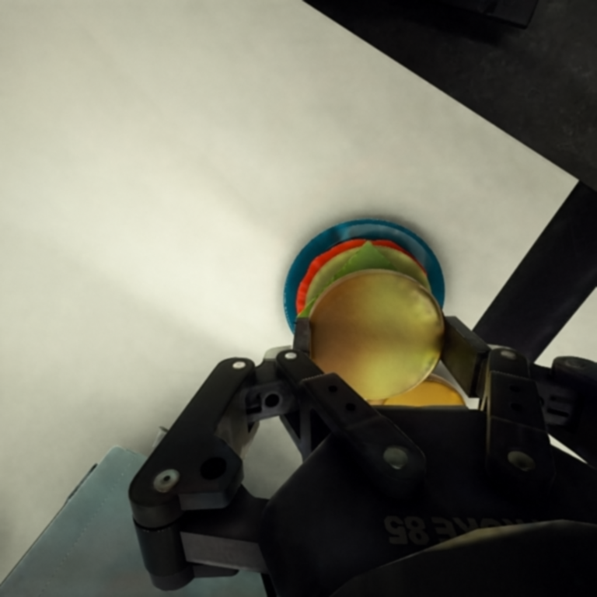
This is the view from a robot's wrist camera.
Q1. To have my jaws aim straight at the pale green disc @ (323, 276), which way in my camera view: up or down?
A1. Up

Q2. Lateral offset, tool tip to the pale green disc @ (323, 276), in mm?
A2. 25 mm left

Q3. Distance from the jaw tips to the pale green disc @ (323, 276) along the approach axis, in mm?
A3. 14 mm

